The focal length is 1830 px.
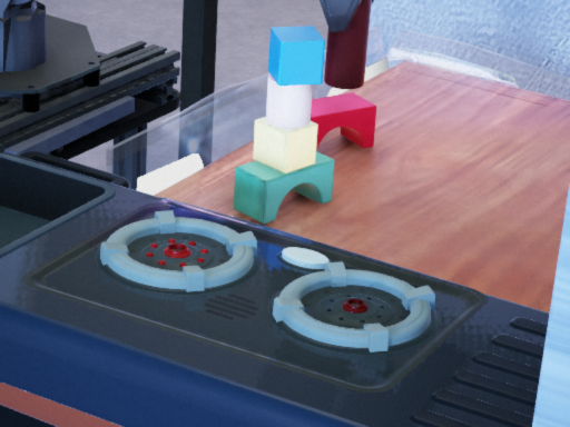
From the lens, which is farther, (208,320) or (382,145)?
(382,145)

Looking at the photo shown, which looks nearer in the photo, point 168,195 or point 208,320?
point 208,320

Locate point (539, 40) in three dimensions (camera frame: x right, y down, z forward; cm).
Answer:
(22.0, -15.0, 157.7)

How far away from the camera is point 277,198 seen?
116.6 centimetres

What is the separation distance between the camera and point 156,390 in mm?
911

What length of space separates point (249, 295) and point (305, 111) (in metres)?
0.207

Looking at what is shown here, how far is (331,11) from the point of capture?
1228mm

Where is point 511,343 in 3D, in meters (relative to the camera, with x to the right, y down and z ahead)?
(0.117, 0.067, 0.943)

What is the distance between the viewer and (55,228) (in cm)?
104.4

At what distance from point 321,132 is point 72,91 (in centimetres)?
20.4

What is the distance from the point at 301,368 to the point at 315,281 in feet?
0.290

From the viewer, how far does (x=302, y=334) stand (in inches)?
37.17

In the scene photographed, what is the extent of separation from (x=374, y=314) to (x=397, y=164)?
320 millimetres

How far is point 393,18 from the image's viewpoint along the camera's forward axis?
65.04 inches

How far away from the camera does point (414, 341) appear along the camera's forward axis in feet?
3.099

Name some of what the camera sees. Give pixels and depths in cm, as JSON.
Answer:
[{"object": "blue cube", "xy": [303, 52], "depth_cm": 113.7}, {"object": "green arch", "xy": [264, 192], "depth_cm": 115.7}, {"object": "yellow cube", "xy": [277, 146], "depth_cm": 116.1}, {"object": "pale stove button", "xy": [293, 256], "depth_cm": 102.3}, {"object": "dark red cylinder", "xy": [352, 57], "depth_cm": 124.2}, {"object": "red arch", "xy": [324, 109], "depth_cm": 127.0}]

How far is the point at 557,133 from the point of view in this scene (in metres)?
1.340

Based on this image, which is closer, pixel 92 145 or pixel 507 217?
pixel 507 217
